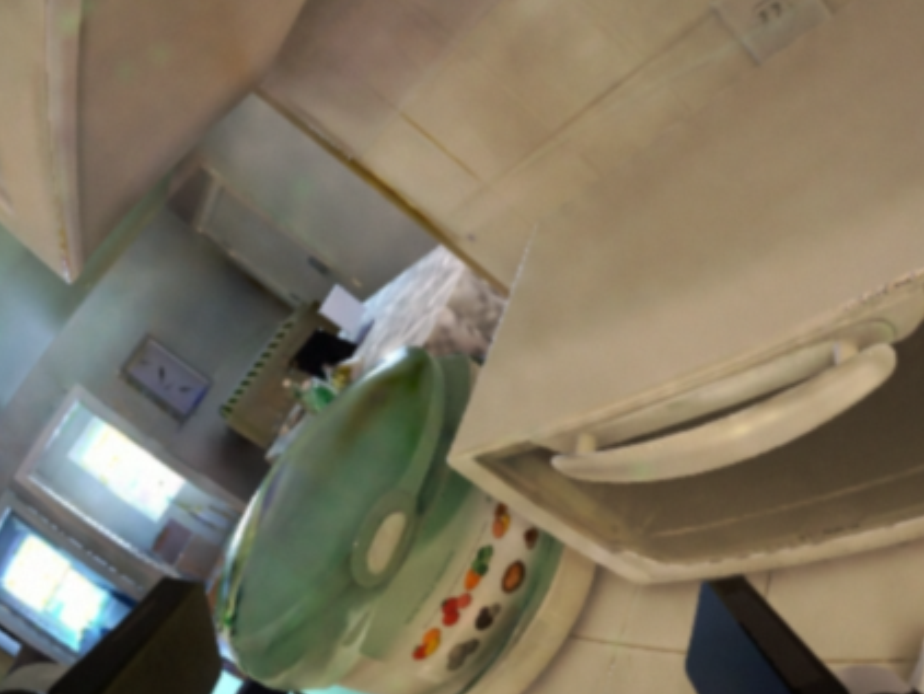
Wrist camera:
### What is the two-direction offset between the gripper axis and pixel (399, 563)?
left by 1.4in, then down by 5.0in

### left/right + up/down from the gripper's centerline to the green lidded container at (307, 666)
left by 3.9in, then down by 8.0in

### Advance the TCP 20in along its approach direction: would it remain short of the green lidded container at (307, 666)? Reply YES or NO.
NO

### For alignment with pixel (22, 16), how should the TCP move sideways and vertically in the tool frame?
left by 7.0in, then up by 6.6in

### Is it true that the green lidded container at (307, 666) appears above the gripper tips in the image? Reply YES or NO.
NO

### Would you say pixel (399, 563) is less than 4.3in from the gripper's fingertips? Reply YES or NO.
NO

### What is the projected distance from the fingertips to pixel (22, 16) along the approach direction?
about 3.2in

